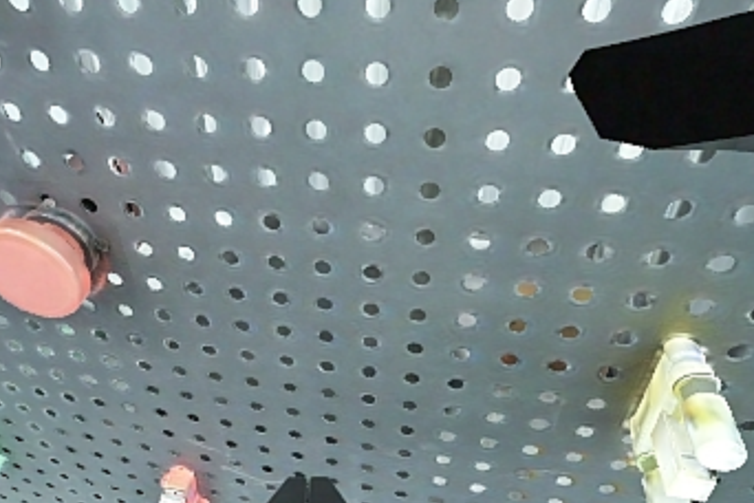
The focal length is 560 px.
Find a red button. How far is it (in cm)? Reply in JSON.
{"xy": [20, 245], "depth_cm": 17.8}
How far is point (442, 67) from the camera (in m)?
0.140
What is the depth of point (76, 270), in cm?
18.3
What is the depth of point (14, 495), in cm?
36.1
